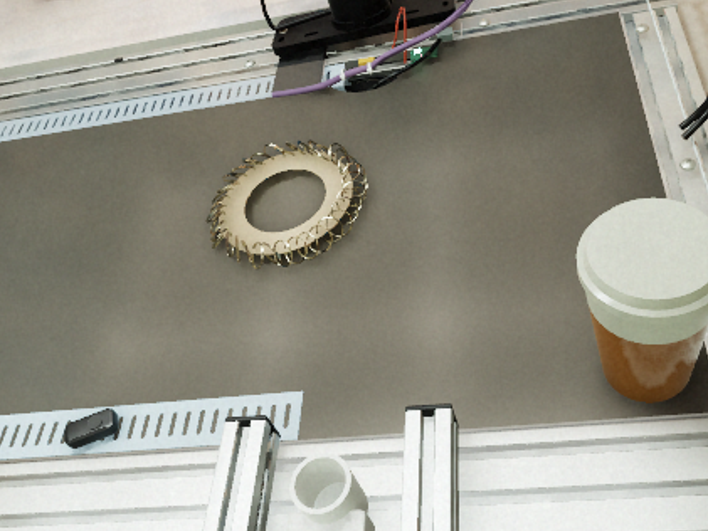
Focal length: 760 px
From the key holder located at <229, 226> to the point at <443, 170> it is 194 mm.
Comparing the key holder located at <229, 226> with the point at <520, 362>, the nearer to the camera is the point at <520, 362>.
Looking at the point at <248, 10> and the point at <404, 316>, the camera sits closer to the point at <404, 316>.
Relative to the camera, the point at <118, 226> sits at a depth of 726 mm.
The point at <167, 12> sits 957 mm from the camera.
